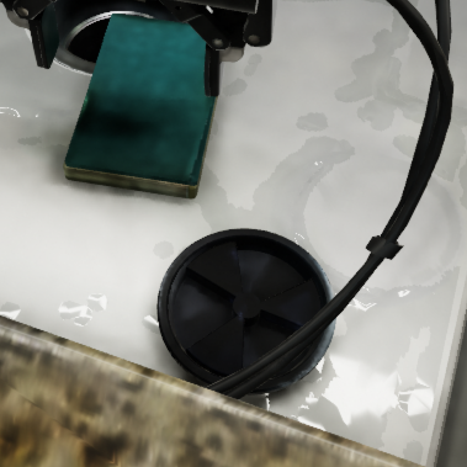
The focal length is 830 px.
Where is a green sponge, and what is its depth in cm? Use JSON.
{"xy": [127, 116], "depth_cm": 47.1}
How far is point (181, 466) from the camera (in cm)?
23.4
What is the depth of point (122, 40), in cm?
50.2
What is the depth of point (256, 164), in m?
0.478
